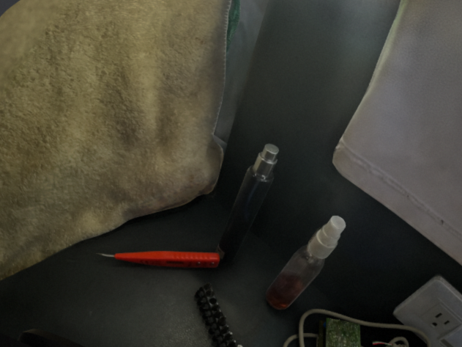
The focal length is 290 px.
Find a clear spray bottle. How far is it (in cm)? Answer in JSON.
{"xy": [277, 293], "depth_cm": 28.1}
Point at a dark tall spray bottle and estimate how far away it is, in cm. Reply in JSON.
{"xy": [241, 218], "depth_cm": 27.7}
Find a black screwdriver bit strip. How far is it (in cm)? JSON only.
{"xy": [214, 320], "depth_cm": 26.0}
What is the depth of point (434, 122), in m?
0.16
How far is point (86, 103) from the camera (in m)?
0.23
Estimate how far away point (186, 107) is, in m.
0.30
